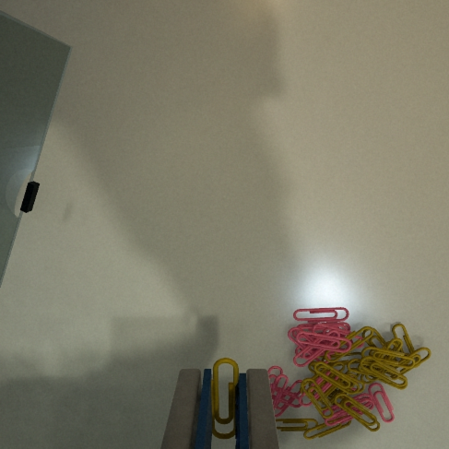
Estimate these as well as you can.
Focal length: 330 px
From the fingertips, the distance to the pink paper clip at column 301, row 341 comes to 8.3 cm.
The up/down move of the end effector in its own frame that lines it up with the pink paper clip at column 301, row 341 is 3.4 cm down.
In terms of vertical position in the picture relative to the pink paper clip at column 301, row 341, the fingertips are further down.
